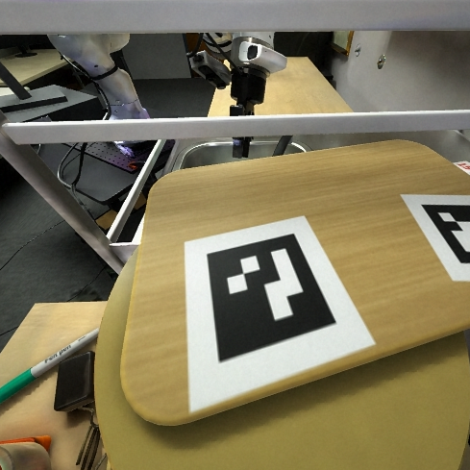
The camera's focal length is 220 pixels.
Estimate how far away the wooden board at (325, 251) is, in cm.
14.4
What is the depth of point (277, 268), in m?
0.11
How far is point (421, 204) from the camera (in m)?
0.15
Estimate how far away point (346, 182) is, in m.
0.16
